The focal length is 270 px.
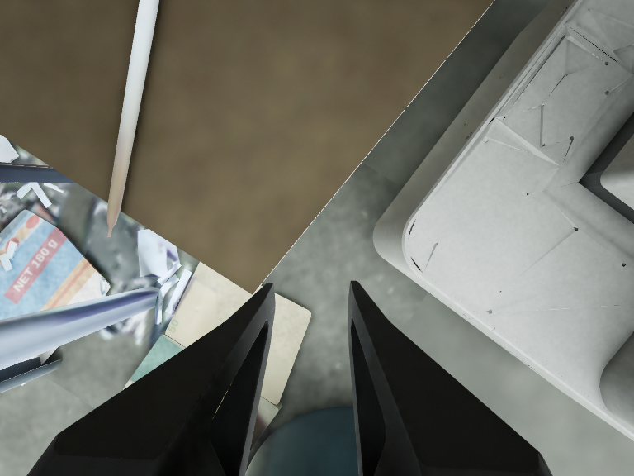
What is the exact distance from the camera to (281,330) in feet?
1.825

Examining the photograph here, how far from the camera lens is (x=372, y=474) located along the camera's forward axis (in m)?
0.077

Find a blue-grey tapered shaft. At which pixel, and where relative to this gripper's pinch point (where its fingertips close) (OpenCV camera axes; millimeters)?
(45, 336), offset (-370, 112, 256)

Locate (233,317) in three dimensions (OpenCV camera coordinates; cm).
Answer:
(-2.5, 2.4, 8.2)

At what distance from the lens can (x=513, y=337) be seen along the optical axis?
0.305 metres

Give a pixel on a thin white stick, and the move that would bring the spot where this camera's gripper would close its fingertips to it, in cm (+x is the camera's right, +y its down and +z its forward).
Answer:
[146, 21], offset (-12.3, -18.3, 8.4)

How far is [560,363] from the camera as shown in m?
0.305

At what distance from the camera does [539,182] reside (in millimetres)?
299

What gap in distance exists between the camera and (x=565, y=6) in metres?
0.309

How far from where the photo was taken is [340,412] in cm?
54.6

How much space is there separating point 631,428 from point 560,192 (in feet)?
0.911

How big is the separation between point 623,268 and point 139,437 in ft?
1.467

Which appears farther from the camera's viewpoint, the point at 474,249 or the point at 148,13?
the point at 474,249

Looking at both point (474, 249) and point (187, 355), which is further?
point (474, 249)

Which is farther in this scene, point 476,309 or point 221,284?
point 221,284

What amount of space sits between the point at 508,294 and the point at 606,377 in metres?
0.138

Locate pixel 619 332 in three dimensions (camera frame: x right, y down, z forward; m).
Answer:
(0.338, 0.105, 0.302)

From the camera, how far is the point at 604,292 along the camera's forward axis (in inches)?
11.82

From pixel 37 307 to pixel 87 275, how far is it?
5.10 inches
